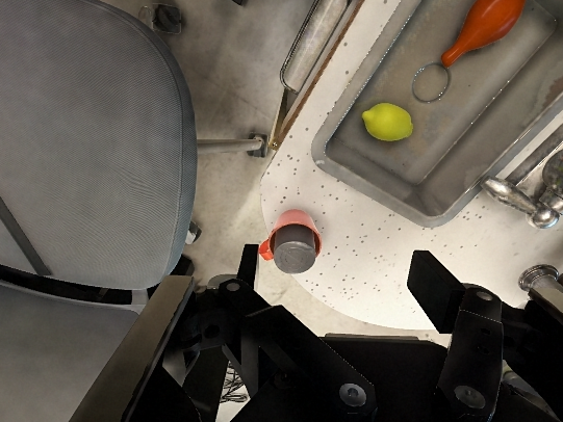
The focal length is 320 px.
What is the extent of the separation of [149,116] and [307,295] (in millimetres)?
907

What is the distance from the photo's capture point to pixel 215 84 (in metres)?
0.837

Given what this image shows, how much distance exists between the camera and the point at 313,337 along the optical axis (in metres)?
0.083

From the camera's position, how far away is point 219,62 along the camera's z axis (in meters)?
0.812

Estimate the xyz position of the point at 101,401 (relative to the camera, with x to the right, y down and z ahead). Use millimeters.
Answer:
(-37, 39, 63)

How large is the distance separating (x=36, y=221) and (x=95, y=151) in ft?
0.598

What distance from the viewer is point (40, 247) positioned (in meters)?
0.542

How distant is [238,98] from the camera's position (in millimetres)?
851

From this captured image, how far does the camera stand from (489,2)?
0.301 metres

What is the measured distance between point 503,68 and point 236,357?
1.326 ft

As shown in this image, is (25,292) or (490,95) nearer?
(490,95)

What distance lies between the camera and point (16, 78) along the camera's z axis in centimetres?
41.4

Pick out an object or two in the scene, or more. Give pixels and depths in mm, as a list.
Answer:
- tap lever (549, 217): 303 mm
- orange toy (490, 12): 303 mm
- yellow lemon (388, 115): 343 mm

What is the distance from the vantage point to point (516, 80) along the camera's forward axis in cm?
35.0

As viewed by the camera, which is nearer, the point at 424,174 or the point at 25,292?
the point at 424,174

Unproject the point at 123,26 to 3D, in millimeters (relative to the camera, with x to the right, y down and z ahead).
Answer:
(-196, -227, 401)

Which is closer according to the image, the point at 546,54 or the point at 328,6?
the point at 546,54

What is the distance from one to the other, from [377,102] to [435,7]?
0.324ft
